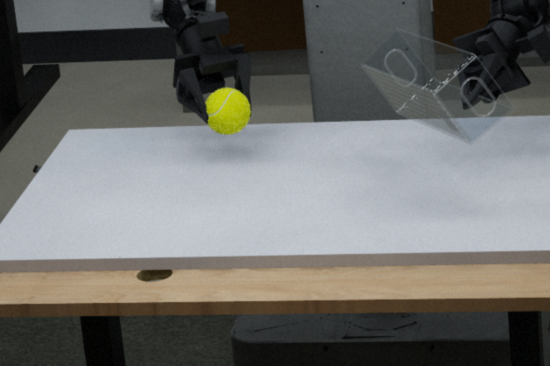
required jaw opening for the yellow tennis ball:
0.06 m
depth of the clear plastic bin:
2.95 m
